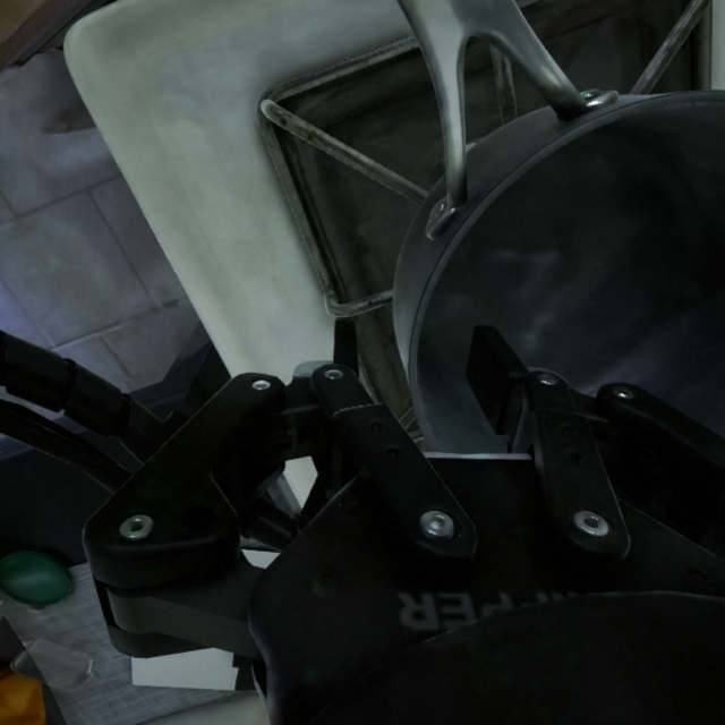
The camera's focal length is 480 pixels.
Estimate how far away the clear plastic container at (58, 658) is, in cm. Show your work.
True size ≈ 10.0 cm
Opposite edges: (19, 652), (91, 678)
Size in pixels = √((91 − 19)² + (678 − 652)²) = 77 px
Distance = focal length × true size ÷ size in pixels = 480 × 10.0 ÷ 77 = 62.3 cm
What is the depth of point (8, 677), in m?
0.668
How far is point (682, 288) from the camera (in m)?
0.250
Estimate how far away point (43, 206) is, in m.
1.099
